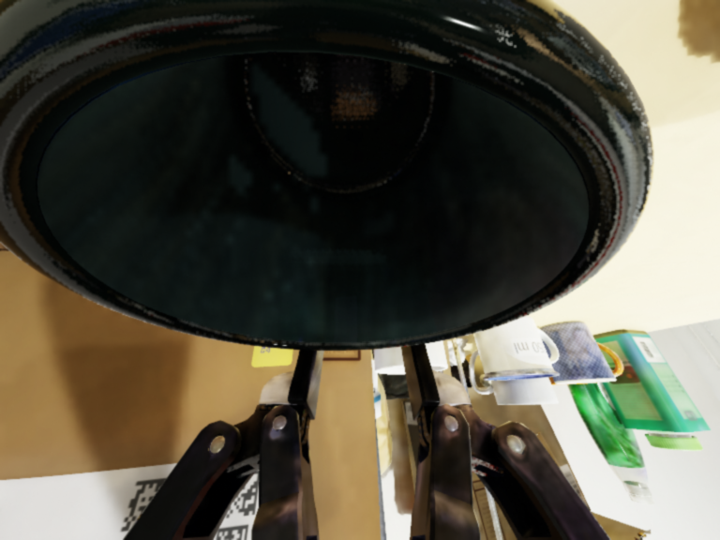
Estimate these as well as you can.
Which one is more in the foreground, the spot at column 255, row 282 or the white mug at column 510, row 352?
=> the spot at column 255, row 282
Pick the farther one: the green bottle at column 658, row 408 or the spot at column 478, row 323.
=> the green bottle at column 658, row 408
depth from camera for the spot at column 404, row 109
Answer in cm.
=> around 9.7 cm
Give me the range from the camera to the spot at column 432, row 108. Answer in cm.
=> around 9.6 cm
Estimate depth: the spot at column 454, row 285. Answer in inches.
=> around 3.2 in
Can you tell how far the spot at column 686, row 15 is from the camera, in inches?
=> around 3.1 in
